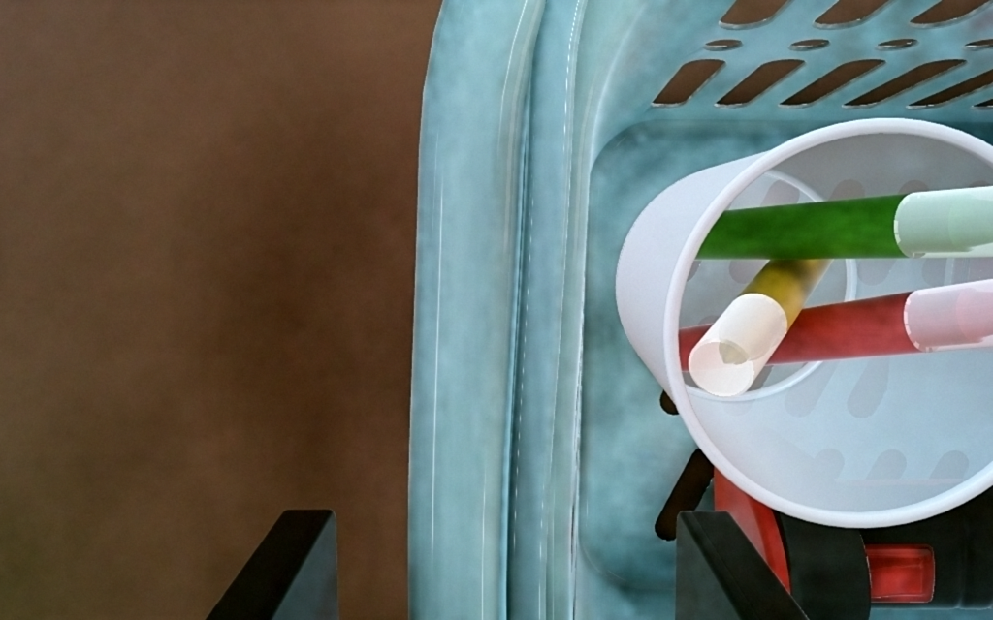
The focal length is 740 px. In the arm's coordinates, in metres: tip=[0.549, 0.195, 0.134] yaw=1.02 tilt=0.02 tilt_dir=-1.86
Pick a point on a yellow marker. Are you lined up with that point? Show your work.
Yellow marker: at (715, 355)
Where the gripper would land: (509, 355)
Error right in the picture ≈ 0.045 m
Error up in the picture ≈ 0.021 m
Picture right, in the arm's axes = (cos(yaw), sin(yaw)) = (cos(1.02), sin(1.02)) = (0.523, 0.852)
Picture up, in the arm's axes = (-sin(yaw), cos(yaw)) = (-0.852, 0.523)
Move = error right × picture right + error up × picture up = 0.045 × (0.523, 0.852) + 0.021 × (-0.852, 0.523) = (0.006, 0.049) m
Target = tip + move = (0.549, 0.195) + (0.006, 0.049) = (0.555, 0.244) m
Length of the move = √(0.006² + 0.049²) = 0.049 m
Lined up (within 0.02 m)? 0.049 ≥ 0.02, so no
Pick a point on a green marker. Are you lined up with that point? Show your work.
Green marker: at (795, 226)
Where the gripper would land: (509, 355)
Error right in the picture ≈ 0.073 m
Error up in the picture ≈ 0.047 m
Picture right, in the arm's axes = (cos(yaw), sin(yaw)) = (cos(1.02), sin(1.02)) = (0.523, 0.852)
Picture up, in the arm's axes = (-sin(yaw), cos(yaw)) = (-0.852, 0.523)
Move = error right × picture right + error up × picture up = 0.073 × (0.523, 0.852) + 0.047 × (-0.852, 0.523) = (-0.002, 0.087) m
Target = tip + move = (0.549, 0.195) + (-0.002, 0.087) = (0.547, 0.282) m
Length of the move = √((-0.002)² + 0.087²) = 0.087 m
Lined up (within 0.02 m)? 0.087 ≥ 0.02, so no
